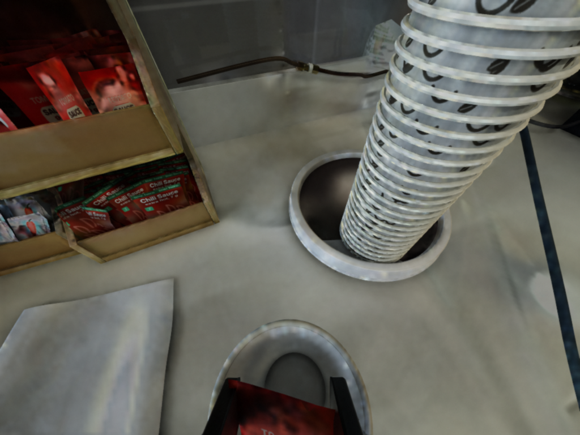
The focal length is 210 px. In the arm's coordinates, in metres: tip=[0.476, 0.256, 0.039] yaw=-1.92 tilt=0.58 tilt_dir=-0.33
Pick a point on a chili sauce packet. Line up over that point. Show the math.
Chili sauce packet: pixel (166, 200)
Going straight down, the gripper lands at: (288, 382)
Gap right in the picture: about -0.157 m
Gap up in the picture: about 0.189 m
Picture right, in the arm's axes = (cos(yaw), sin(yaw)) = (cos(-1.92), sin(-1.92)) = (-0.342, -0.940)
Picture up, in the arm's axes = (-sin(yaw), cos(yaw)) = (0.940, -0.342)
Move = gap right * picture right + gap up * picture up = -0.157 * (-0.342, -0.940) + 0.189 * (0.940, -0.342) = (0.231, 0.083) m
Target = tip + move = (0.476, 0.256) + (0.231, 0.083) = (0.707, 0.339) m
Length of the move = sqrt(0.231^2 + 0.083^2) = 0.245 m
Lined up before the move (within 0.02 m)? 0.245 >= 0.02, so no
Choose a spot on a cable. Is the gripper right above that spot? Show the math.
Cable: pixel (563, 311)
Going straight down, the gripper lands at: (288, 382)
Gap right in the picture: about 0.211 m
Gap up in the picture: about 0.046 m
Picture right, in the arm's axes = (cos(yaw), sin(yaw)) = (cos(-1.92), sin(-1.92)) = (-0.342, -0.940)
Picture up, in the arm's axes = (-sin(yaw), cos(yaw)) = (0.940, -0.342)
Move = gap right * picture right + gap up * picture up = 0.211 * (-0.342, -0.940) + 0.046 * (0.940, -0.342) = (-0.029, -0.214) m
Target = tip + move = (0.476, 0.256) + (-0.029, -0.214) = (0.447, 0.042) m
Length of the move = sqrt((-0.029)^2 + (-0.214)^2) = 0.216 m
Lined up (within 0.02 m)? 0.216 >= 0.02, so no
